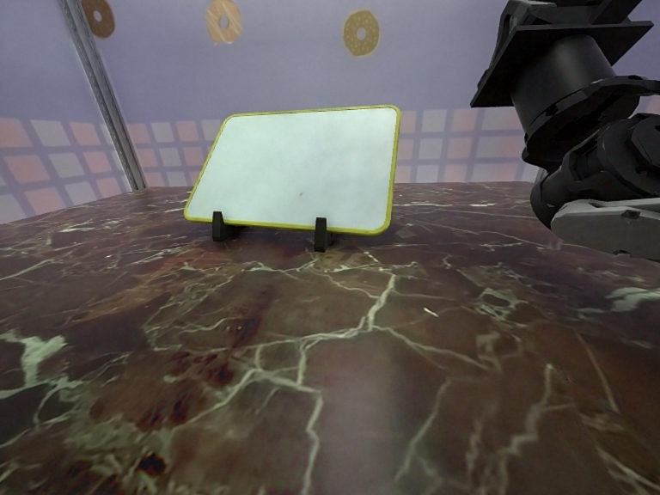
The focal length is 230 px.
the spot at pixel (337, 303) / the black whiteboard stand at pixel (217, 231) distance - 21.2 cm
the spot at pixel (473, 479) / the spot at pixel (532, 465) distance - 2.7 cm
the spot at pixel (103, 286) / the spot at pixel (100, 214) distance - 35.1 cm
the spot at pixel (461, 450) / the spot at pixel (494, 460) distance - 1.3 cm
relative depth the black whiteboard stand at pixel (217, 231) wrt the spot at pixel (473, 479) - 22.4 cm
